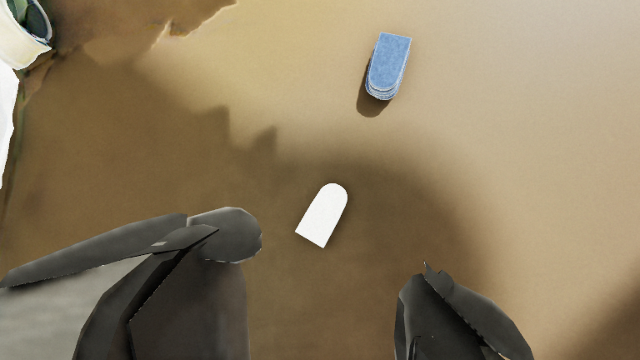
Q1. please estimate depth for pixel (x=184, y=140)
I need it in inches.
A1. 8.1 inches

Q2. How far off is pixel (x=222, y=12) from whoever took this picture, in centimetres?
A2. 22.4 centimetres

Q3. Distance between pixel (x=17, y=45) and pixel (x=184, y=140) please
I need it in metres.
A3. 0.128 metres

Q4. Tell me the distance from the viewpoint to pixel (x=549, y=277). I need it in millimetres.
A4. 162 millimetres

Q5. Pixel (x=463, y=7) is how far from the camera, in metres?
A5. 0.202 metres

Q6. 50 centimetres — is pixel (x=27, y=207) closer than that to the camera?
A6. yes

